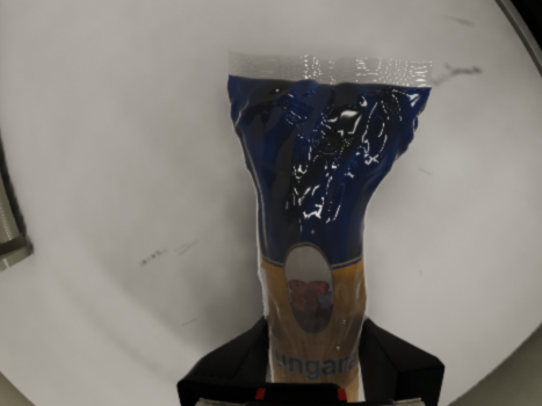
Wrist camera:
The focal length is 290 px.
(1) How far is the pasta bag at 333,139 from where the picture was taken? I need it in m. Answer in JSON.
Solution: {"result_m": 0.105}
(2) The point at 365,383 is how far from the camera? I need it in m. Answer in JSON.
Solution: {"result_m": 0.132}
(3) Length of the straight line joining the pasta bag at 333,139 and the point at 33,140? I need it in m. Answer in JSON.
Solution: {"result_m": 0.213}
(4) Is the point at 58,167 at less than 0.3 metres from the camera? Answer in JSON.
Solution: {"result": true}
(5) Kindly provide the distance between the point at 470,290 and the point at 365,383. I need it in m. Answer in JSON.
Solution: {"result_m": 0.119}
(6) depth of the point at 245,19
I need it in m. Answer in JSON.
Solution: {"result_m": 0.142}
